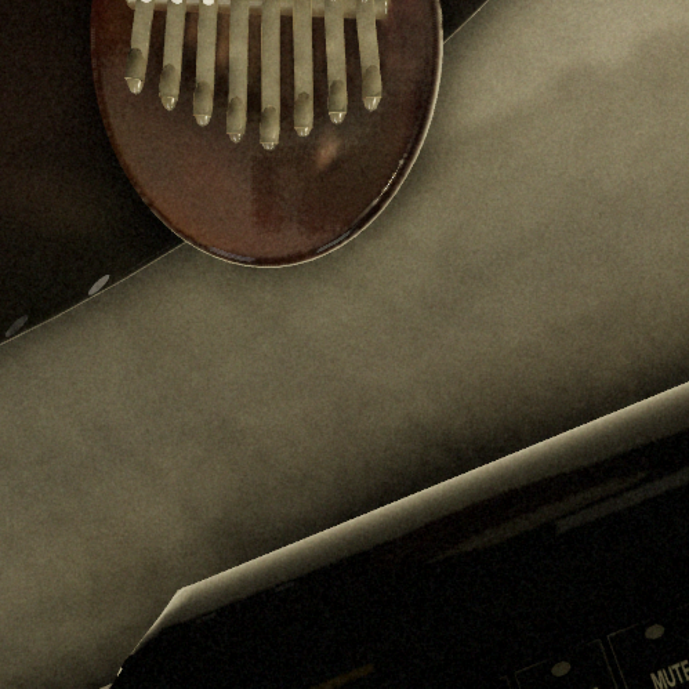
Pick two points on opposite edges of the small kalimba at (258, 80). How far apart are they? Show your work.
Real span ≈ 5.6 cm
Opposite edges: (93, 80), (440, 80)
Span in the image = 440 - 93 = 347 px
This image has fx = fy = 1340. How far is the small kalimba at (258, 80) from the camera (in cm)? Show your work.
Distance from the camera = focal length * real span / span in the image = 1340 * 5.6 / 347 = 21.6 cm
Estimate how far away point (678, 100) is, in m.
0.24
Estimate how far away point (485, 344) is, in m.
0.25
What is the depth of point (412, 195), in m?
0.24
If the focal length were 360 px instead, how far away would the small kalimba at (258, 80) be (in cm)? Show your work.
Distance from the camera = focal length * real span / span in the image = 360 * 5.6 / 347 = 5.8 cm
